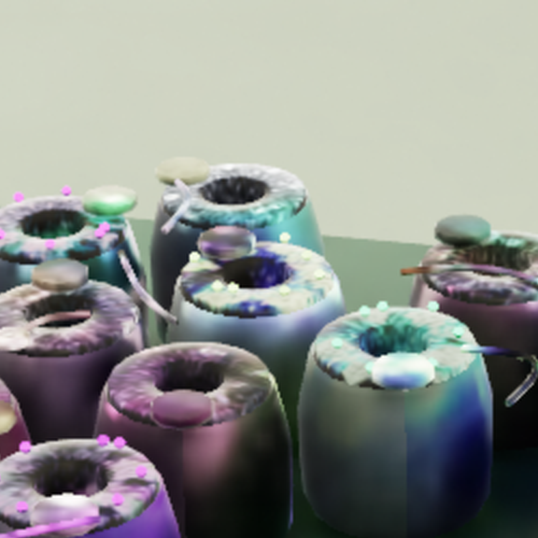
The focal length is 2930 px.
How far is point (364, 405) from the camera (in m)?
0.75
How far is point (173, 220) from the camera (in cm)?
83.5
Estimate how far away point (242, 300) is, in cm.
79.5
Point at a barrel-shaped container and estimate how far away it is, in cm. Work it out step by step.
Location: (433, 450)
Endpoints: (354, 535), (443, 314)
Size in pixels = sqrt((443 - 354)^2 + (535 - 314)^2) = 238 px
Actual size: about 6.4 cm
Depth = focal length * actual size / size in pixels = 2930 * 6.4 / 238 = 78.8 cm
